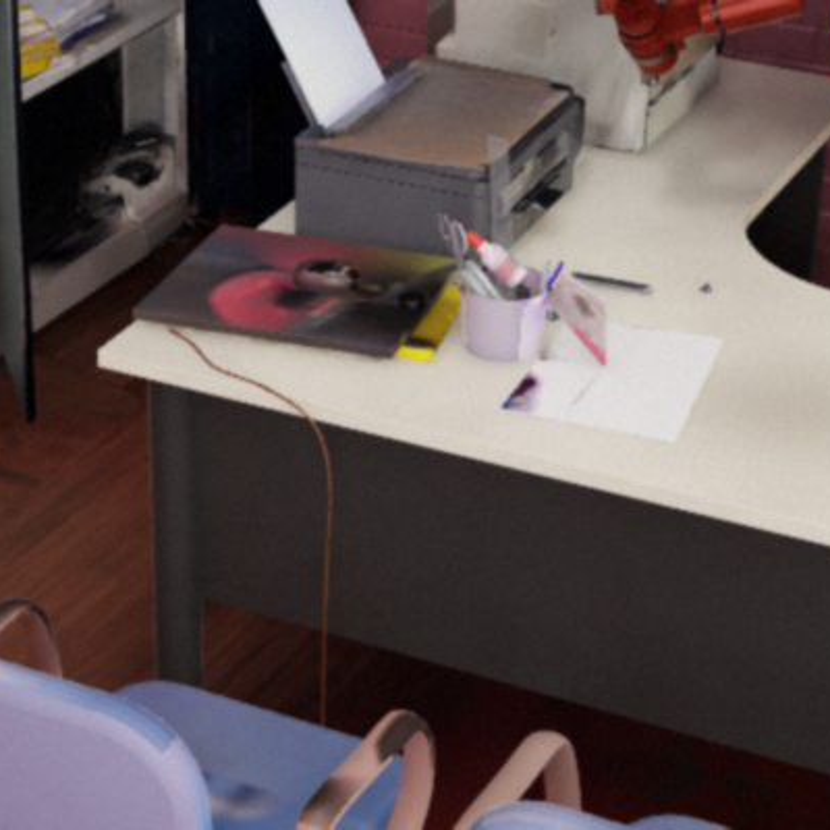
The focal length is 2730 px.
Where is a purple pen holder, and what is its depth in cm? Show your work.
Pixel: (494, 322)
Edge pixels: (462, 317), (545, 312)
Size in the image = √((545 − 462)² + (317 − 312)²) = 83 px
Actual size ≈ 11.0 cm
Depth = focal length × actual size ÷ size in the image = 2730 × 11.0 ÷ 83 = 361.8 cm
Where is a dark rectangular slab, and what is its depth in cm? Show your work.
Pixel: (243, 274)
Edge pixels: (172, 271), (429, 309)
Size in the image = √((429 − 172)² + (309 − 271)²) = 260 px
Actual size ≈ 37.6 cm
Depth = focal length × actual size ÷ size in the image = 2730 × 37.6 ÷ 260 = 394.8 cm
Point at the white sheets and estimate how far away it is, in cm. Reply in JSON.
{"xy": [652, 395], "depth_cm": 356.7}
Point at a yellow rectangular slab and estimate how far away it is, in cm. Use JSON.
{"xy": [411, 349], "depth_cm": 366.9}
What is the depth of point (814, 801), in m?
4.035
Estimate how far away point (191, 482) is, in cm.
379.6
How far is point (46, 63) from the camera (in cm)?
517.2
